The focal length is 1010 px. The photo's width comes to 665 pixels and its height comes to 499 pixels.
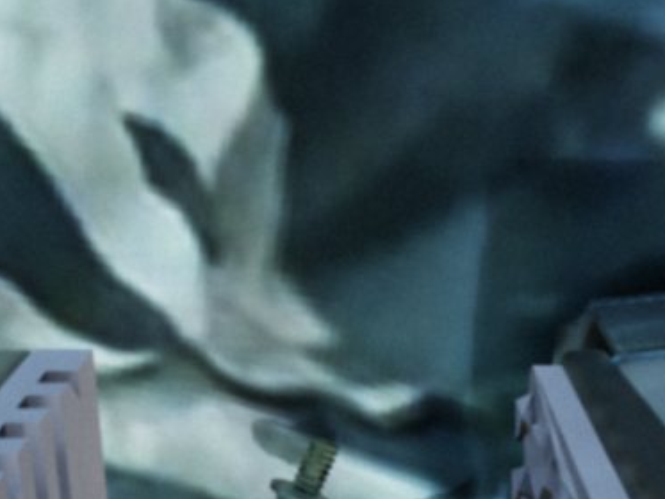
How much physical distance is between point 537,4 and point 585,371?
0.251 feet

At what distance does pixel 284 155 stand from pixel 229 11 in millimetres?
19

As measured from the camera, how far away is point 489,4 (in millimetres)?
131

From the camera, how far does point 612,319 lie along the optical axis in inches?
5.13

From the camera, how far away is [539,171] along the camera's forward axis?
0.445 feet

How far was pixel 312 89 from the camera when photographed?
13.1 centimetres

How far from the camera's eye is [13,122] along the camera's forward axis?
0.138 meters

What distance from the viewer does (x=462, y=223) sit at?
13.9 cm

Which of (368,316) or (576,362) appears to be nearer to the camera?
(576,362)

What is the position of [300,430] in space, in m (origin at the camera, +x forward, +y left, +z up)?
(0.144, 0.005, -0.026)

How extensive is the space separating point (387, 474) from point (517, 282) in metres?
0.034

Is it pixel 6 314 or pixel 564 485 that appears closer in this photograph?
pixel 564 485

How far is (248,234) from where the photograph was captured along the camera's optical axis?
0.140 m

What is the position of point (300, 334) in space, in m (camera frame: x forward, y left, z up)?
(0.141, 0.004, -0.012)

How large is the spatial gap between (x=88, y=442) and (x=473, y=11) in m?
0.084

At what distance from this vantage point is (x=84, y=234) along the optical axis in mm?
142

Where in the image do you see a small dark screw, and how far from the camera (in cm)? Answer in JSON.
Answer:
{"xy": [289, 494], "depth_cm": 13.8}
